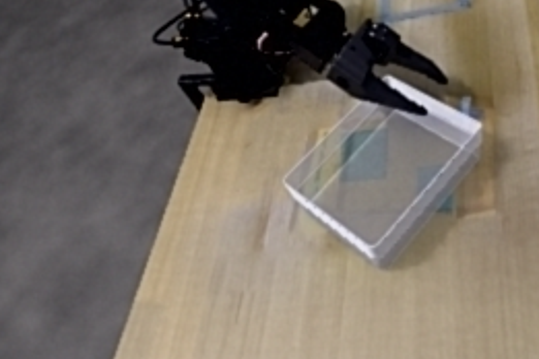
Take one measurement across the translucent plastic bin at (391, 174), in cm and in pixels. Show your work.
Physical span ≈ 15.9 cm
Opposite edges: (330, 230), (437, 101)
Span in pixels = sqrt((437 - 330)^2 + (230 - 101)^2) = 168 px
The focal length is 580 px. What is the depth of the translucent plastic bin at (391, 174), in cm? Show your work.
Distance = focal length * physical span / span in pixels = 580 * 15.9 / 168 = 54.9 cm
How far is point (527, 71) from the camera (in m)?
0.612
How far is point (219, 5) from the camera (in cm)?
57.8
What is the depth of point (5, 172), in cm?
192.0
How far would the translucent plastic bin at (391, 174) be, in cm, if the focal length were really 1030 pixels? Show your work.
Distance = focal length * physical span / span in pixels = 1030 * 15.9 / 168 = 97.5 cm
